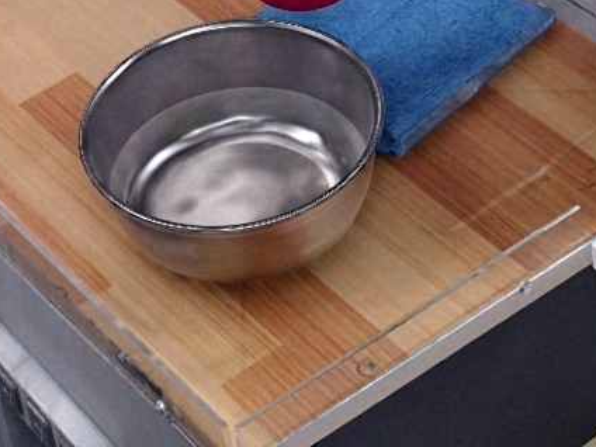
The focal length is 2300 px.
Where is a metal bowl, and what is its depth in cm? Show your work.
Location: (217, 201)
Opposite edges: (79, 150), (374, 150)
Size in pixels = 374 − 79 = 295 px
True size ≈ 11.1 cm
Distance = focal length × true size ÷ size in pixels = 2300 × 11.1 ÷ 295 = 86.5 cm
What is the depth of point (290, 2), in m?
0.88
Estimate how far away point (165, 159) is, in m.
0.92
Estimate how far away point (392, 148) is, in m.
0.90
